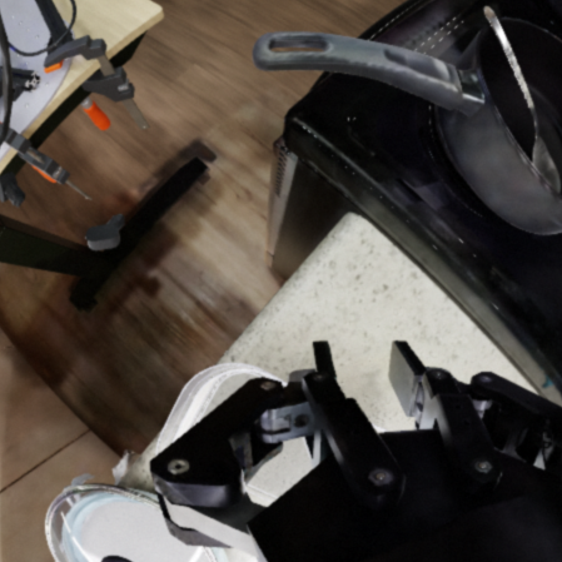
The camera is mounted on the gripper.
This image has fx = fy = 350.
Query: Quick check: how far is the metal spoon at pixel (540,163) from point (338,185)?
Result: 8.1 inches
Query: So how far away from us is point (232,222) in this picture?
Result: 46.6 inches
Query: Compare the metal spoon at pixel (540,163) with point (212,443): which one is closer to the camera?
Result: Point (212,443)
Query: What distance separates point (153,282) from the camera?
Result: 45.3 inches
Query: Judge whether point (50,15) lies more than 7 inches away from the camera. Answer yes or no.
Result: Yes
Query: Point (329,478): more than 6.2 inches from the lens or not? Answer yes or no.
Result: No
